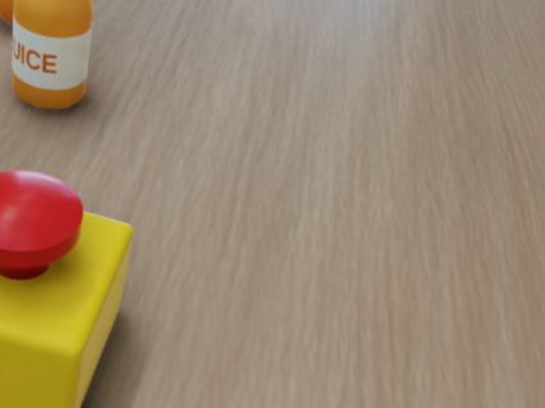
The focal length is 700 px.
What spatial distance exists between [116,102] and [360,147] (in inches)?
6.33

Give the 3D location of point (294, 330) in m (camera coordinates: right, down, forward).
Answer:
(0.010, 0.061, 0.335)

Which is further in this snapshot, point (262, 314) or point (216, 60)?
point (216, 60)

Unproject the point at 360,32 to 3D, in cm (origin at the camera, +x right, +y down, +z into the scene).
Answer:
(7.5, -14.6, 59.2)

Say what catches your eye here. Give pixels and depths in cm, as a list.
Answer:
- toy juice bottle (42,29): 37.1 cm

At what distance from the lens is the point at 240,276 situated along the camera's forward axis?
35.2 centimetres

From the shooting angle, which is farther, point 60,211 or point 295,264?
point 295,264

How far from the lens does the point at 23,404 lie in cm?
25.6

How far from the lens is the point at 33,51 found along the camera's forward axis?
1.247ft

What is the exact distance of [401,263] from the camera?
391 mm

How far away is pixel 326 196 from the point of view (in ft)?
1.37

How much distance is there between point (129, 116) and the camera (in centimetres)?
42.4

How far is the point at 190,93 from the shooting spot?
0.46m

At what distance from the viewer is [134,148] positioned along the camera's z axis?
404 mm

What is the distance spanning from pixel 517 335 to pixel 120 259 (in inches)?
8.72

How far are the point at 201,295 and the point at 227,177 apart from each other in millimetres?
92

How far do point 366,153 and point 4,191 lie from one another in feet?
0.90

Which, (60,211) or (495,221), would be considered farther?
(495,221)
